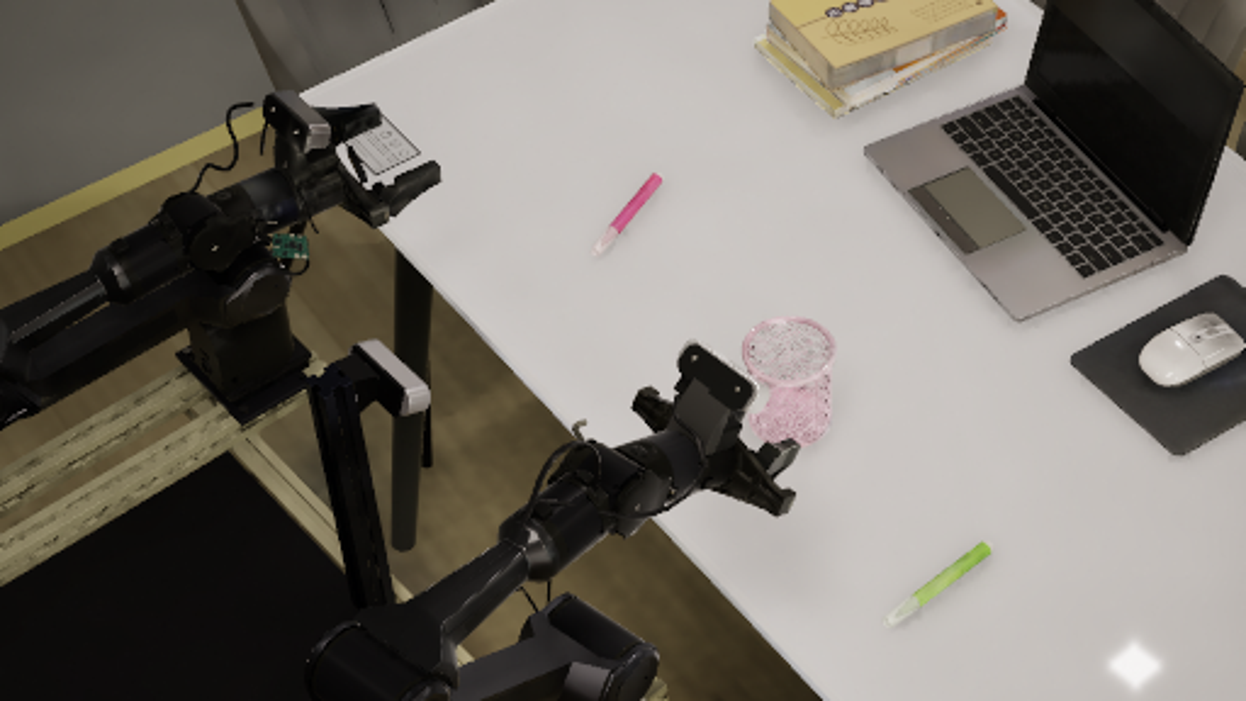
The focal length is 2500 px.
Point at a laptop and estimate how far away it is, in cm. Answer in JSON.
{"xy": [1071, 147], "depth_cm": 260.4}
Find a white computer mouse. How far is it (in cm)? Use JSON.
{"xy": [1164, 351], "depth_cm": 237.1}
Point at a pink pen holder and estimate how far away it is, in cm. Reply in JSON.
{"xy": [809, 417], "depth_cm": 237.2}
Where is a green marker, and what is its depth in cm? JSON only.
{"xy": [945, 580], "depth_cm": 221.8}
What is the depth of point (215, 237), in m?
2.289
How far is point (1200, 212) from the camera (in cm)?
246.4
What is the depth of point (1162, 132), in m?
2.488
